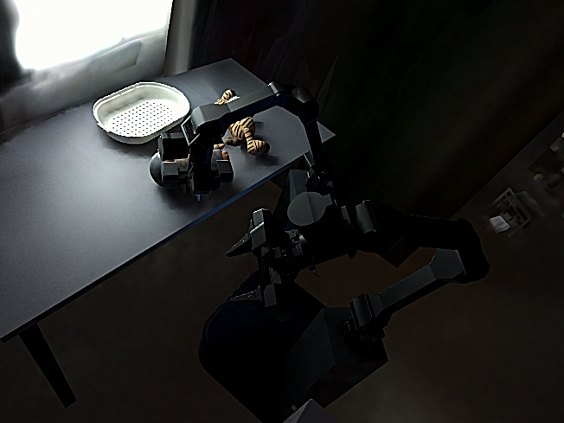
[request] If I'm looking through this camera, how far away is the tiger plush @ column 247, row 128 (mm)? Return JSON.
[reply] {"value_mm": 1244}
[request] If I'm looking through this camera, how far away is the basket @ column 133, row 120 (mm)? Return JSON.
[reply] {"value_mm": 1233}
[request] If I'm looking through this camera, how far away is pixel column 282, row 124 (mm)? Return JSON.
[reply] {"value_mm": 1433}
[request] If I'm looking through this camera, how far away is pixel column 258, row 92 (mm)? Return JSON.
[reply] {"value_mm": 886}
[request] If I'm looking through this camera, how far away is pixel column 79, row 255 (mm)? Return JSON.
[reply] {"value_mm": 895}
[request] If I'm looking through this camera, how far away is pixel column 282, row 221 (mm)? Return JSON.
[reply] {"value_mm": 1349}
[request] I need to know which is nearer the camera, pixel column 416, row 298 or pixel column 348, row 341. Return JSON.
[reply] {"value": "pixel column 416, row 298"}
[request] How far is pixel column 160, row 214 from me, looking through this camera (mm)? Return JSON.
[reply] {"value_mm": 1033}
